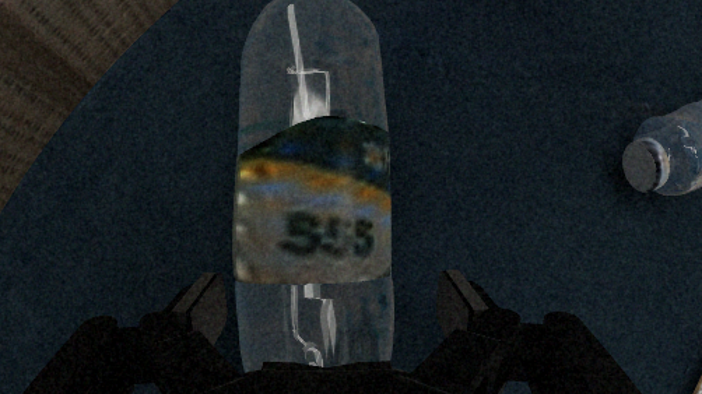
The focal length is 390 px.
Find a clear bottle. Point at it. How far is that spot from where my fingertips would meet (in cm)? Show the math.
Where the fingertips would meet: at (330, 289), depth ≈ 15.4 cm
Clear bottle: at (323, 282), depth ≈ 12.9 cm
Ahead = object depth - fingertip depth = 12.9 - 15.4 = -2.5 cm
Right of the fingertips ≈ -0.2 cm
Down from the fingertips ≈ -0.8 cm
Total distance = √(ahead² + right² + down²) = √((-2.5)² + (-0.2)² + (-0.8)²) = 2.6 cm
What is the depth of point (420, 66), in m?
0.211
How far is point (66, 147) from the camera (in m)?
0.199
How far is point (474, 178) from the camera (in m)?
0.203
